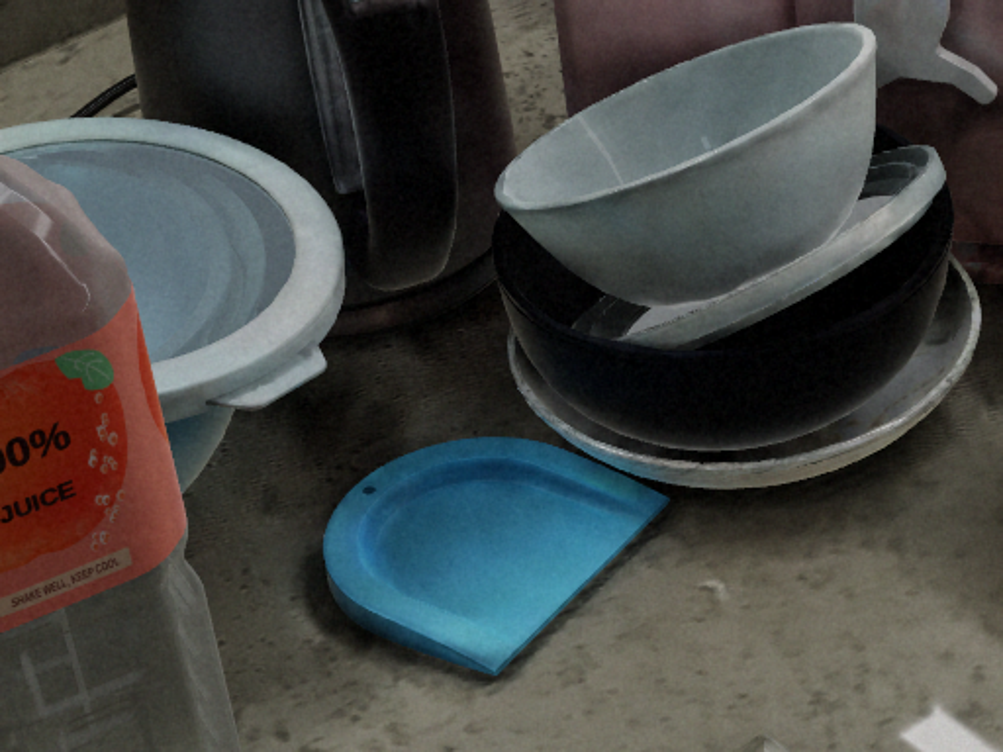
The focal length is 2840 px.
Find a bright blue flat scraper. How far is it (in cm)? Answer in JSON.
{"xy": [471, 529], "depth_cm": 103.2}
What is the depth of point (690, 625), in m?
0.98
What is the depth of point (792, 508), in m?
1.03
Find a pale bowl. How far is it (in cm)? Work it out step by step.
Pixel: (731, 130)
Edge pixels: (550, 254), (875, 92)
Apparent size = √((875 - 550)² + (254 - 92)²) = 363 px
Physical size ≈ 12.8 cm
Distance from the camera = focal length · physical size / apparent size = 2840 · 12.8 / 363 = 100.1 cm
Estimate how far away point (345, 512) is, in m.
1.04
